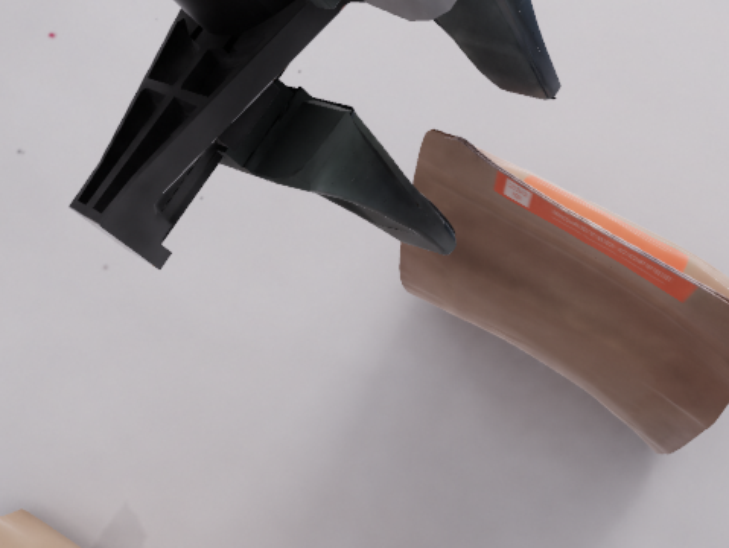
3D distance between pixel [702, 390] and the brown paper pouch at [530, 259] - 6.6 centimetres
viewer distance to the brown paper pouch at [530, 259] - 34.0 centimetres
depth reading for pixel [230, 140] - 24.4 centimetres
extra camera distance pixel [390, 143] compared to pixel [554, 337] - 13.0 centimetres
